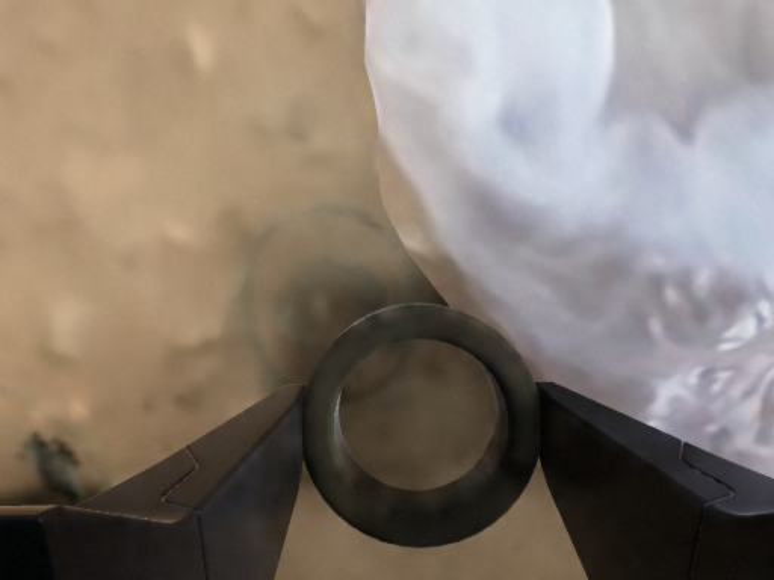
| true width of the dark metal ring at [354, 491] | 4.8 cm |
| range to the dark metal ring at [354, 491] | 10.3 cm |
